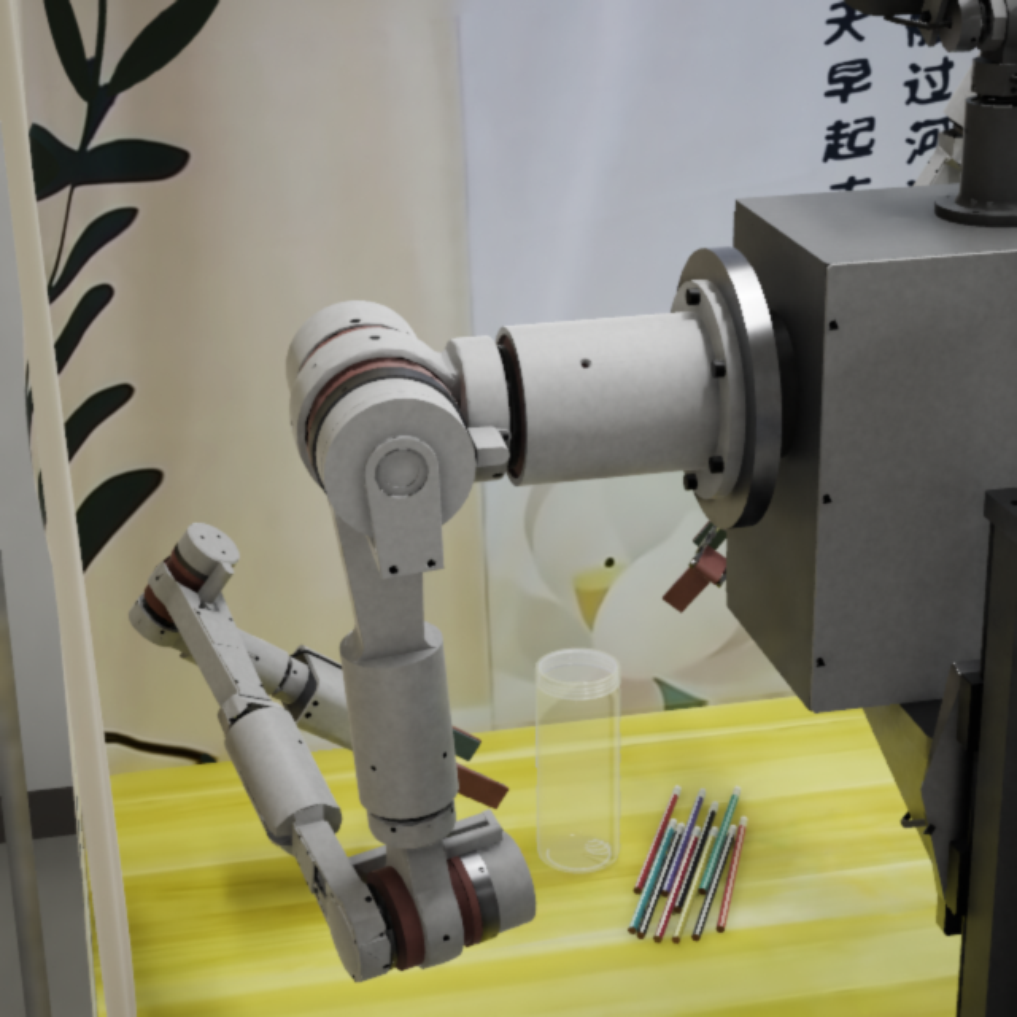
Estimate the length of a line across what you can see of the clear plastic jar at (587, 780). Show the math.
Actual size ≈ 6.9 cm
Opposite edges: (537, 780), (619, 780)
Apparent size = 619 - 537 = 82 px
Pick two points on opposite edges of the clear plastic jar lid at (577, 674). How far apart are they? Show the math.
Actual size ≈ 7.1 cm
Opposite edges: (535, 674), (621, 674)
Apparent size = 621 - 535 = 86 px
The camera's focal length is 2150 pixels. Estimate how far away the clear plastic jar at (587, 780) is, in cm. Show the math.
Distance = focal length × actual size / apparent size = 2150 × 6.9 / 82 = 180.9 cm
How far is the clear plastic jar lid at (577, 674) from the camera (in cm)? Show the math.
Distance = focal length × actual size / apparent size = 2150 × 7.1 / 86 = 177.5 cm
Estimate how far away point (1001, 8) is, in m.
1.212
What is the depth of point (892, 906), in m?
1.765
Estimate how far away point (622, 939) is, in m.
1.725
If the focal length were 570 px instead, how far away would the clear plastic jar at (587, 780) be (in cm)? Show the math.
Distance = focal length × actual size / apparent size = 570 × 6.9 / 82 = 48.0 cm
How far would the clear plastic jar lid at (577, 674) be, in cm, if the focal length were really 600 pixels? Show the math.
Distance = focal length × actual size / apparent size = 600 × 7.1 / 86 = 49.5 cm
